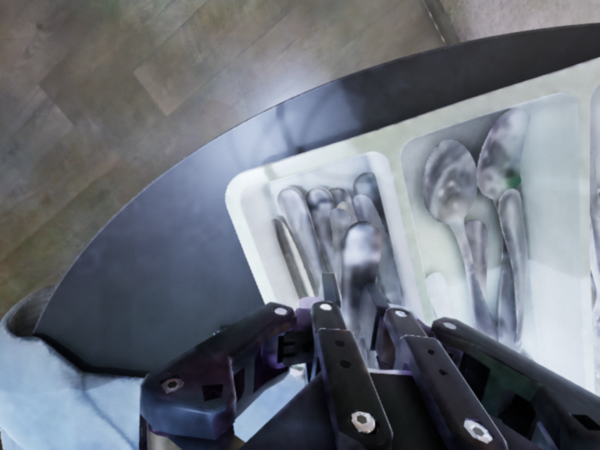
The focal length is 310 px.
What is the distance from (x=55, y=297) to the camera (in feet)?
0.895

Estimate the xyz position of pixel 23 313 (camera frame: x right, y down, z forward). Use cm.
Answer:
(-27.4, 8.8, 30.6)

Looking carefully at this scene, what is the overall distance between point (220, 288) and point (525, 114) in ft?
0.795

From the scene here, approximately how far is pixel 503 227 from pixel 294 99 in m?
0.163

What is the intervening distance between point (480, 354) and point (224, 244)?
7.30 inches

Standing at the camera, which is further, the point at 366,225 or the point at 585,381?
the point at 585,381

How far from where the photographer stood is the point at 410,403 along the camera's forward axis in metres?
0.081

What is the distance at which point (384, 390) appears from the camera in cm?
8.6

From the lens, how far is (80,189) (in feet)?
3.371

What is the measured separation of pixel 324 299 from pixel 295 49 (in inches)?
34.35

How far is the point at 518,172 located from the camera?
203mm

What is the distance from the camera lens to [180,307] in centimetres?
26.6

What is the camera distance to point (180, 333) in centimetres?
27.5

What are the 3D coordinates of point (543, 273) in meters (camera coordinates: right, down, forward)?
(0.167, 0.034, 0.212)

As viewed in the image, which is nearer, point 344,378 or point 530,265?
point 344,378

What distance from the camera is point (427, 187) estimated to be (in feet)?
0.664

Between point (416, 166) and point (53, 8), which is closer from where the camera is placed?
point (416, 166)
